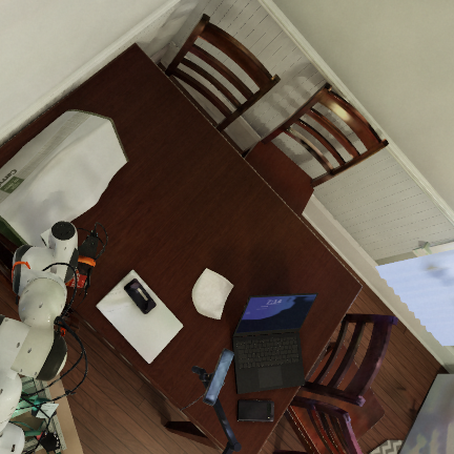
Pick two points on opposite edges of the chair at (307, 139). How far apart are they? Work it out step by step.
Real span ≈ 40.6 cm
Opposite edges: (288, 116), (336, 175)
Span in pixels = √((336 − 288)² + (175 − 116)²) = 76 px
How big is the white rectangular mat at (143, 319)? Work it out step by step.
Real span ≈ 29.4 cm
Opposite edges: (114, 288), (166, 344)
Span in pixels = √((166 − 114)² + (344 − 288)²) = 76 px
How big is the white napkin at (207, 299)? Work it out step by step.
Real span ≈ 17.8 cm
Opposite edges: (202, 314), (218, 274)
Span in pixels = √((218 − 202)² + (314 − 274)²) = 43 px
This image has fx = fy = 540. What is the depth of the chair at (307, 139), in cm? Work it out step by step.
Depth = focal length × real span / span in pixels = 540 × 40.6 / 76 = 288.5 cm
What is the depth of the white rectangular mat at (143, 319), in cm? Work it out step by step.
Depth = focal length × real span / span in pixels = 540 × 29.4 / 76 = 208.9 cm
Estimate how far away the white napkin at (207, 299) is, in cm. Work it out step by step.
Depth = focal length × real span / span in pixels = 540 × 17.8 / 43 = 223.5 cm
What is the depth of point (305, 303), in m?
2.228
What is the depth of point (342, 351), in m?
2.810
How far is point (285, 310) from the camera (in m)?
2.212
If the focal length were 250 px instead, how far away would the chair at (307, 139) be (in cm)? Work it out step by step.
Depth = focal length × real span / span in pixels = 250 × 40.6 / 76 = 133.6 cm
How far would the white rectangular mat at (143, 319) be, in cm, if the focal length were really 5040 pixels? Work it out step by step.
Depth = focal length × real span / span in pixels = 5040 × 29.4 / 76 = 1949.7 cm
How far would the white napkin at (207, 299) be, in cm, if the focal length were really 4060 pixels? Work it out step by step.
Depth = focal length × real span / span in pixels = 4060 × 17.8 / 43 = 1680.7 cm
